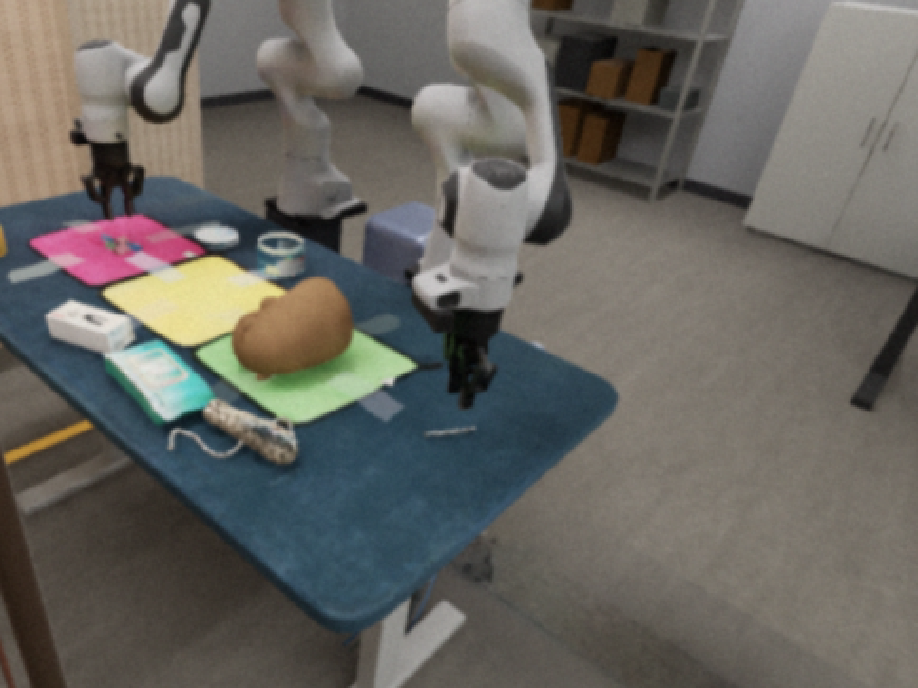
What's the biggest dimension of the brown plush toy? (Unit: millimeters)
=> approx. 207 millimetres
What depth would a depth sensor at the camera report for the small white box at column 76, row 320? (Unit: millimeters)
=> approx. 1181 millimetres
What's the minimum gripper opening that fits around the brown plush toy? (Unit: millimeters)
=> approx. 127 millimetres
